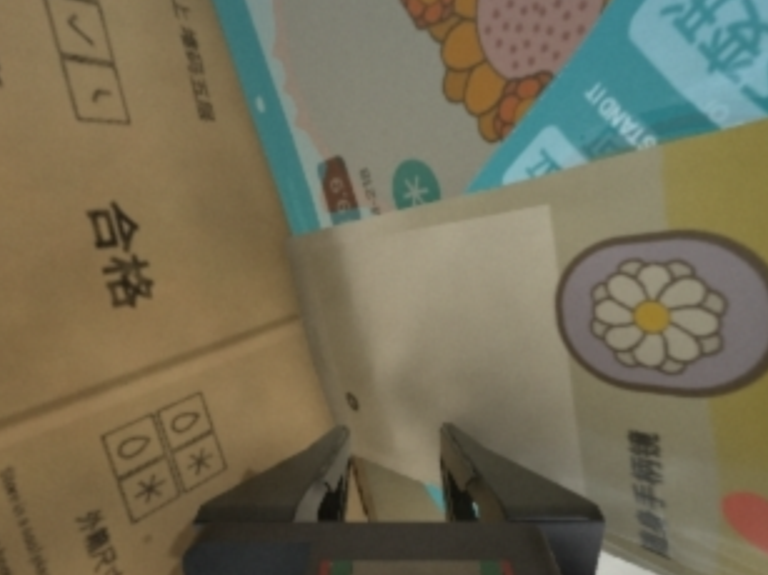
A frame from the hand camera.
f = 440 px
- Vertically, in the gripper's view, how far is pixel (431,471) from the jaws' center line? A rough figure will do.
- down: 2 cm
- Is pixel (431,471) right of the gripper or left of it?
- right
- how much to nudge the hand left or right for pixel (161,381)
A rough figure will do.
- left: 9 cm
